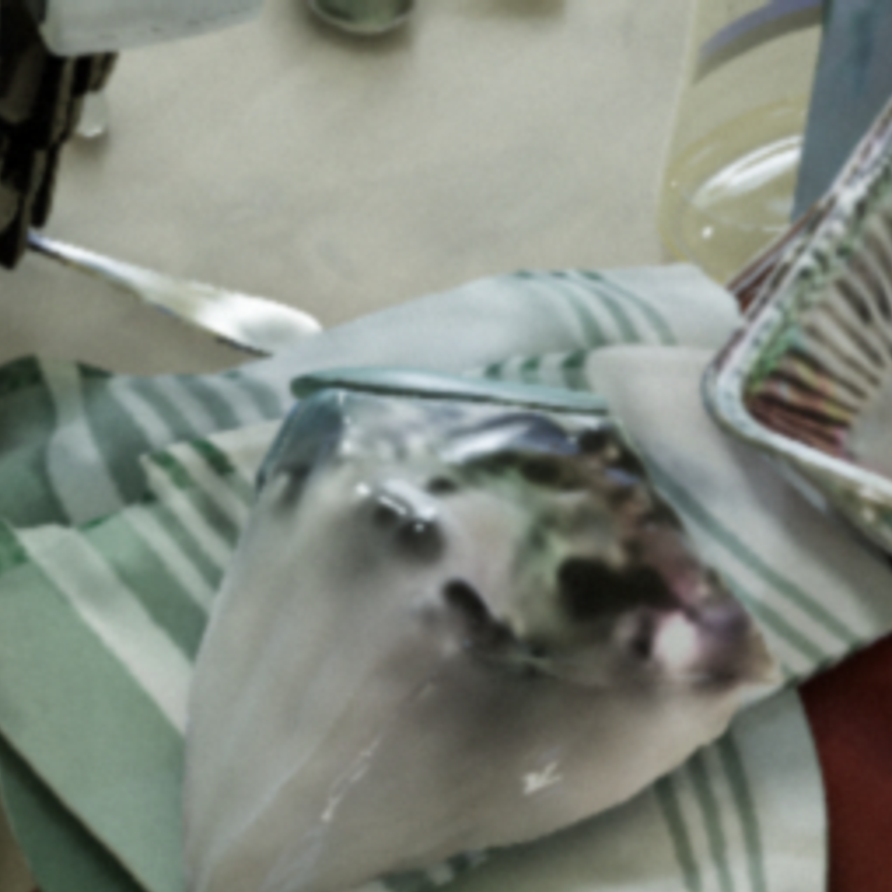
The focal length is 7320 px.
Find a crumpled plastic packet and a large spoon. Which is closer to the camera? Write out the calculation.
Crumpled plastic packet: pixel (491, 652), depth ≈ 190.1 cm
Large spoon: pixel (197, 309), depth ≈ 222.8 cm
Depths: 190.1 < 222.8
Closer: crumpled plastic packet
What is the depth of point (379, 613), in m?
1.901
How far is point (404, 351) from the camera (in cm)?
201.9
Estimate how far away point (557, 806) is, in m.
1.914
